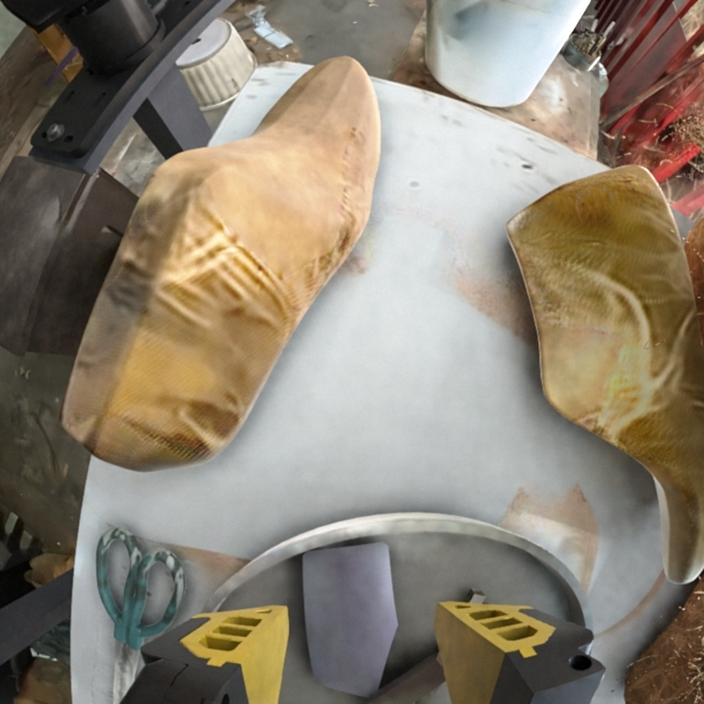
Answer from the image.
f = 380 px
the flat angular block at (335, 622) sideways distance from gripper: Left by 1 cm
gripper lateral delta to the teal handled scissors: Left by 13 cm
the flat angular block at (335, 622) depth along approach from fingertips: 4 cm
Up or down in image to aim the jaws at the teal handled scissors: Down
